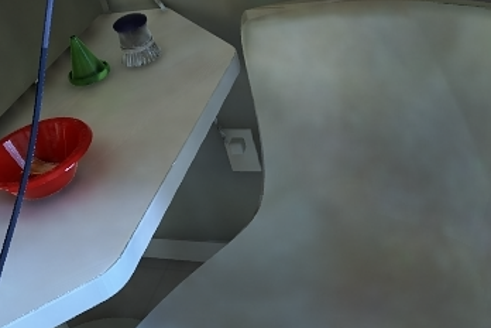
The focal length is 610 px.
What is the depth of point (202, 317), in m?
0.879
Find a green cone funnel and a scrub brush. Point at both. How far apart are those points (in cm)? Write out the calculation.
Green cone funnel: pixel (81, 57), depth ≈ 98.7 cm
Scrub brush: pixel (144, 50), depth ≈ 100.2 cm
Difference across the image ≈ 10.2 cm
Depth difference = 100.2 - 98.7 = 1.5 cm
Total distance = √(difference across the image² + depth difference²) = √(10.2² + 1.5²) = 10.3 cm
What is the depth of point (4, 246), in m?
0.323
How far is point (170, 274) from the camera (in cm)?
159.6
